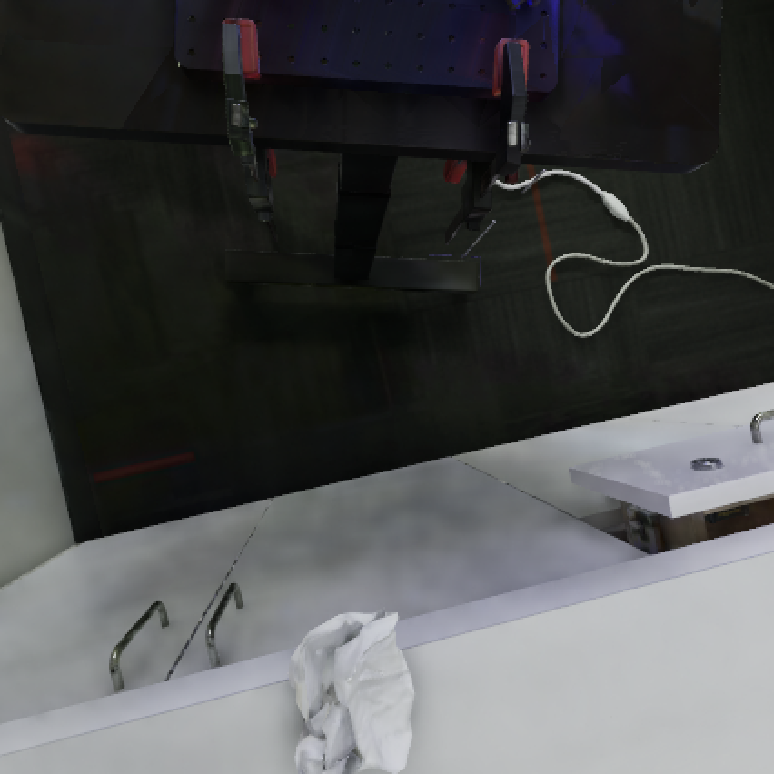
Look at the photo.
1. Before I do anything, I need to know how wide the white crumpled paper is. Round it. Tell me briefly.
To grasp the white crumpled paper, the gripper must open about 0.07m.
